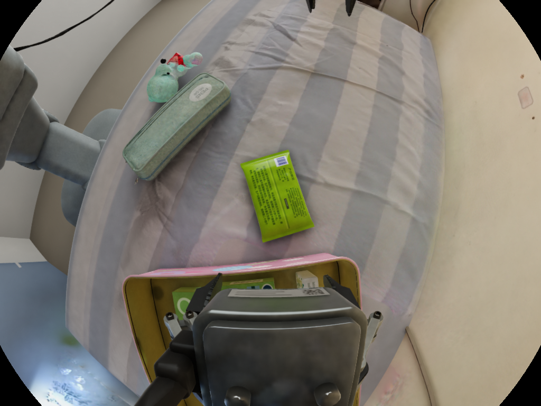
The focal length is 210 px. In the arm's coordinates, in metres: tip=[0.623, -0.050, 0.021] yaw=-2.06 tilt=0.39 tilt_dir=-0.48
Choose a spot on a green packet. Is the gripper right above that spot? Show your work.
Green packet: pixel (274, 190)
Going straight down, the gripper lands at: (272, 270)
Gap right in the picture ≈ 0.003 m
Gap up in the picture ≈ 0.092 m
Picture right, in the arm's axes = (cos(yaw), sin(yaw)) = (cos(-2.06), sin(-2.06)) = (-0.470, -0.883)
Picture up, in the arm's axes = (-sin(yaw), cos(yaw)) = (0.883, -0.470)
Move = gap right * picture right + gap up * picture up = 0.003 * (-0.470, -0.883) + 0.092 * (0.883, -0.470) = (0.080, -0.046) m
New position = tip + move = (0.623, -0.050) + (0.080, -0.046) = (0.703, -0.096) m
Length of the move = sqrt(0.080^2 + (-0.046)^2) = 0.092 m
Lined up (within 0.02 m)? 0.092 >= 0.02, so no
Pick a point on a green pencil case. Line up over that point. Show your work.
Green pencil case: pixel (190, 118)
Going straight down, the gripper lands at: (272, 270)
Gap right in the picture ≈ -0.112 m
Gap up in the picture ≈ 0.192 m
Picture right, in the arm's axes = (cos(yaw), sin(yaw)) = (cos(-2.06), sin(-2.06)) = (-0.470, -0.883)
Picture up, in the arm's axes = (-sin(yaw), cos(yaw)) = (0.883, -0.470)
Move = gap right * picture right + gap up * picture up = -0.112 * (-0.470, -0.883) + 0.192 * (0.883, -0.470) = (0.222, 0.009) m
New position = tip + move = (0.623, -0.050) + (0.222, 0.009) = (0.845, -0.041) m
Length of the move = sqrt(0.222^2 + 0.009^2) = 0.222 m
Lined up already (within 0.02 m)? 0.222 >= 0.02, so no
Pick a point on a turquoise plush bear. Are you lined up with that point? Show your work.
Turquoise plush bear: pixel (169, 86)
Going straight down, the gripper lands at: (272, 270)
Gap right in the picture ≈ -0.164 m
Gap up in the picture ≈ 0.262 m
Picture right, in the arm's axes = (cos(yaw), sin(yaw)) = (cos(-2.06), sin(-2.06)) = (-0.470, -0.883)
Picture up, in the arm's axes = (-sin(yaw), cos(yaw)) = (0.883, -0.470)
Move = gap right * picture right + gap up * picture up = -0.164 * (-0.470, -0.883) + 0.262 * (0.883, -0.470) = (0.308, 0.022) m
New position = tip + move = (0.623, -0.050) + (0.308, 0.022) = (0.931, -0.028) m
Length of the move = sqrt(0.308^2 + 0.022^2) = 0.309 m
Lined up (within 0.02 m)? 0.309 >= 0.02, so no
